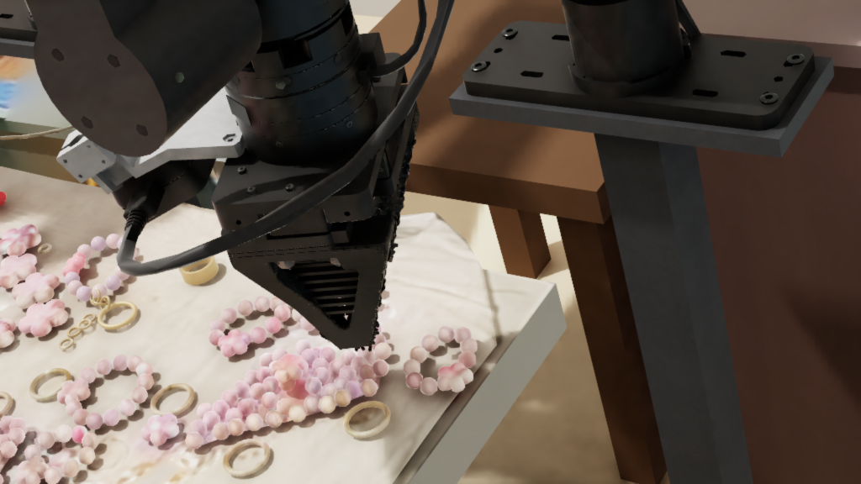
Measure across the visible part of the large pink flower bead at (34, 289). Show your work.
Real size ≈ 2.7 cm
Edge pixels: (15, 299), (58, 278)
Size in pixels = √((58 - 15)² + (299 - 278)²) = 48 px
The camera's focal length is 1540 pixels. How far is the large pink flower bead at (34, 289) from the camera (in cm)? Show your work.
Distance = focal length · real size / size in pixels = 1540 · 2.7 / 48 = 86.6 cm
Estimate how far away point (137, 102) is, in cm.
52.1
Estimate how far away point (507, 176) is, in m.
1.16
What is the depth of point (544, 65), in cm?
90.9
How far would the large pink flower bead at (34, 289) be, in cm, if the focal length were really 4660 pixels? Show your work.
Distance = focal length · real size / size in pixels = 4660 · 2.7 / 48 = 262.1 cm
